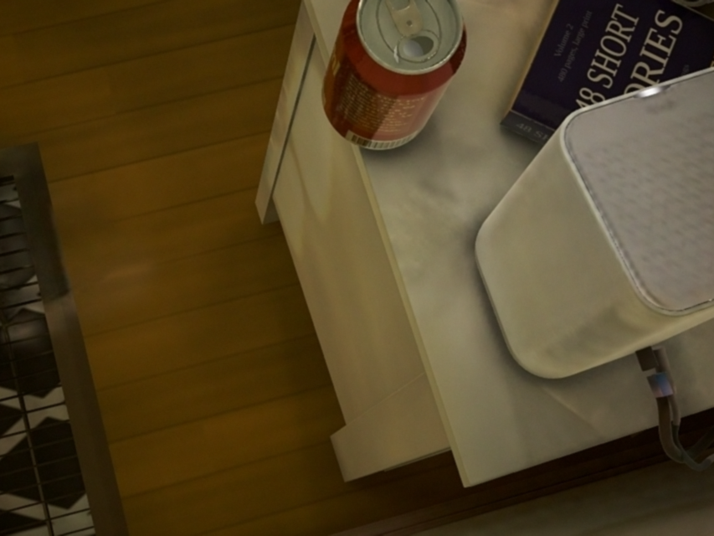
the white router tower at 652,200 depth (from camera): 0.58m
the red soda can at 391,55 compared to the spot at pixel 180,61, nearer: the red soda can at 391,55
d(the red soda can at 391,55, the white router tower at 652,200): 0.16m
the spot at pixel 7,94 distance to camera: 1.43m
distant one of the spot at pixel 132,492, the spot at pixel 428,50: the spot at pixel 132,492
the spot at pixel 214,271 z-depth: 1.42m
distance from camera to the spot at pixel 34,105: 1.43m
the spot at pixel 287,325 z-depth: 1.42m
